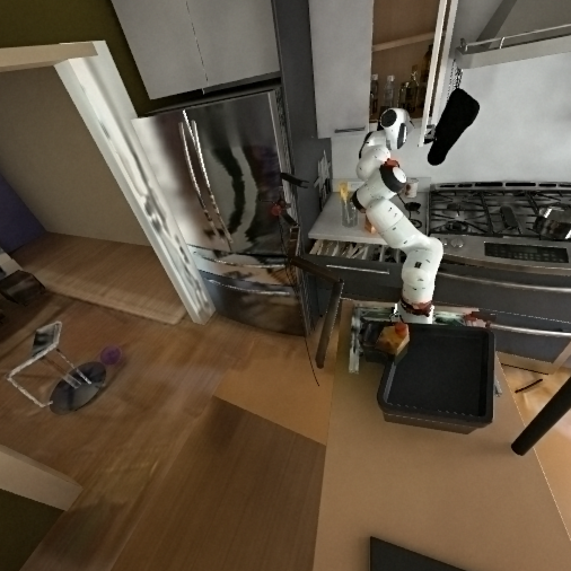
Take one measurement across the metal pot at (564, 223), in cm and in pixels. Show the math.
True span ≈ 15.4 cm
Opposite edges: (560, 206), (560, 239)
Span in pixels = 239 − 206 = 33 px
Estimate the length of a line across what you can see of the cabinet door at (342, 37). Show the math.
True span ≈ 30.1 cm
Opposite edges: (311, 37), (372, 37)
Span in pixels = 372 − 311 = 61 px
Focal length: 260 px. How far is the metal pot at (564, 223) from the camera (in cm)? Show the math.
Depth = focal length × true span ÷ span in pixels = 260 × 15.4 ÷ 33 = 121.3 cm
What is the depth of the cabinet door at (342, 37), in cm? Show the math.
Depth = focal length × true span ÷ span in pixels = 260 × 30.1 ÷ 61 = 128.3 cm
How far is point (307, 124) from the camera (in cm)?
149.3
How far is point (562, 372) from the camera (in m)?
1.613
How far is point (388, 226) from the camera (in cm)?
96.4
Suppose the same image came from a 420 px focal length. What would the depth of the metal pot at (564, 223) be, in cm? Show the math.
Depth = focal length × true span ÷ span in pixels = 420 × 15.4 ÷ 33 = 196.0 cm
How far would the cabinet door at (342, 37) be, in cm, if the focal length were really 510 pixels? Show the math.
Depth = focal length × true span ÷ span in pixels = 510 × 30.1 ÷ 61 = 251.7 cm
